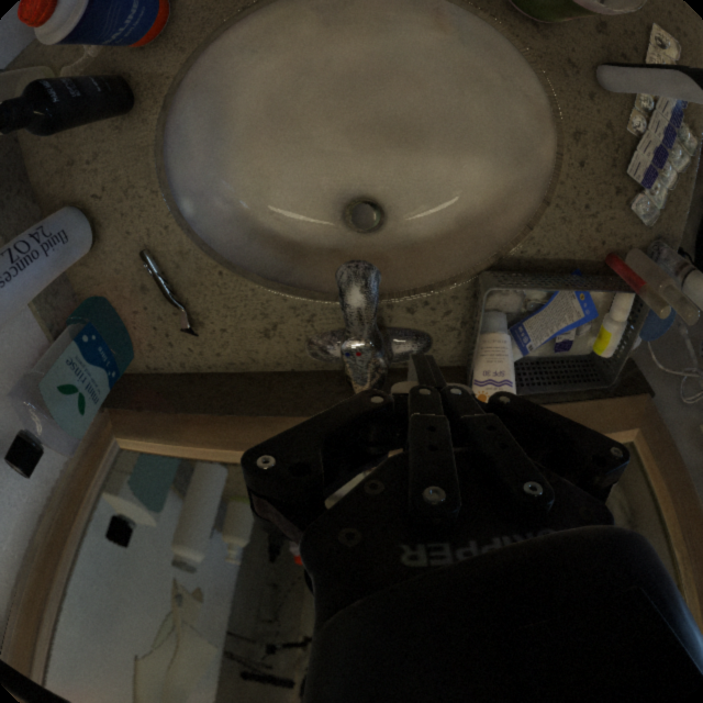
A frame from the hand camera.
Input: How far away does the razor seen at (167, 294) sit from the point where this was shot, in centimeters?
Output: 36.9
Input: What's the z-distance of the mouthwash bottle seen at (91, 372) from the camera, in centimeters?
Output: 34.7
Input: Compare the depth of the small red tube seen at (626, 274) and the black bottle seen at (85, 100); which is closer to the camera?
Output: black bottle
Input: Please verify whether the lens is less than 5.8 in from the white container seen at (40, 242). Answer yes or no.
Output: no
